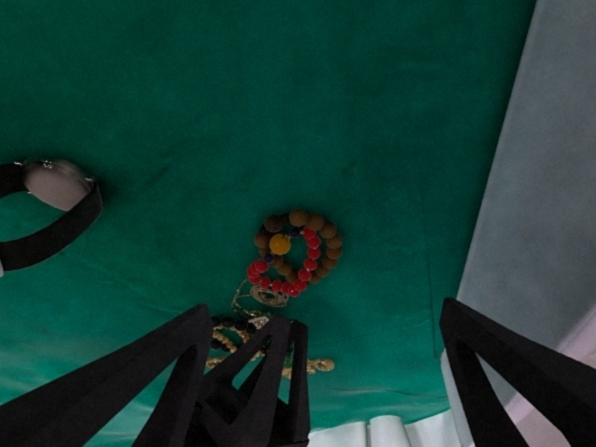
Query: Is the brown wooden bead bracelet at [316, 275] more in the foreground than the black strap wristwatch at [61, 179]? Answer yes or no.
Result: no
Query: From where the camera sits, does the red bead bracelet at [280, 242] lie nearer than the point at [70, 43]? Answer yes or no.
Result: no
Query: What distance separates the point at [229, 166] from the camera?
Result: The depth is 189 mm.
Query: Can you tell me which is farther away, the point at [40, 279] or the point at [126, 434]?
Result: The point at [126, 434] is further away.
Query: Between the point at [79, 118] and the point at [388, 420], how much farther out is the latter?
Result: About 330 mm.
